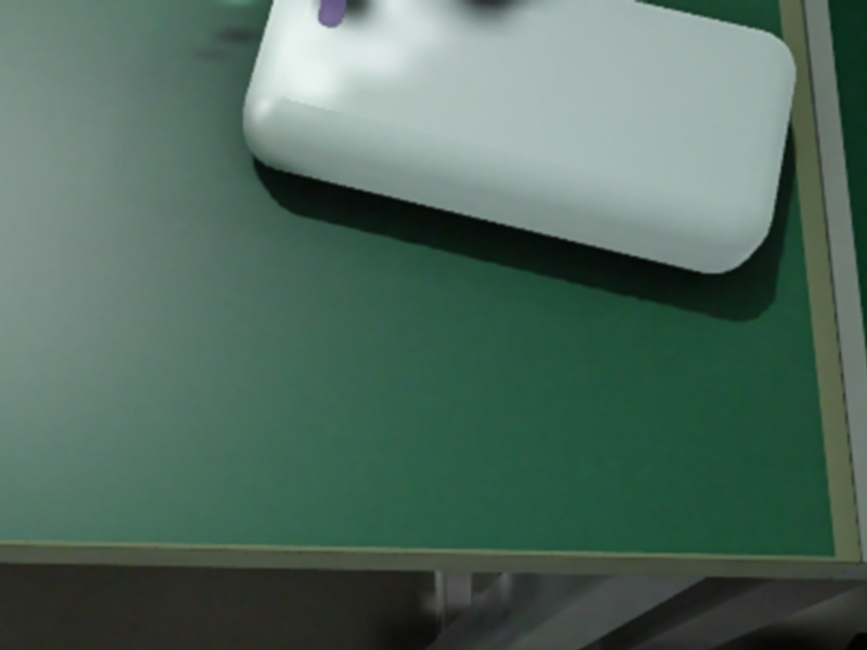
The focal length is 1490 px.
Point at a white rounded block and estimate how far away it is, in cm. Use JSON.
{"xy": [685, 95], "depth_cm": 42.0}
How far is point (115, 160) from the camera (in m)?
0.448
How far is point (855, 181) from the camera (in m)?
0.448
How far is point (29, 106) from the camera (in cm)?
45.3
